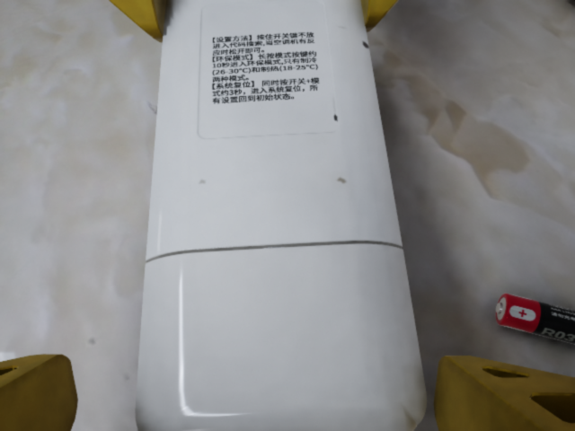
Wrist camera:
<question>Is the black battery at pixel x=545, y=317 found on the right side of the jaws from the camera's view? Yes or no?</question>
<answer>yes</answer>
<question>How much further along its pointing direction must the tool tip go to reach the level of the black battery at pixel x=545, y=317? A rough figure will do.</question>
<answer>0.05 m</answer>
<question>Fingertips to the surface at x=206, y=8, what's the distance? A rough figure will do.</question>
<answer>0.09 m</answer>
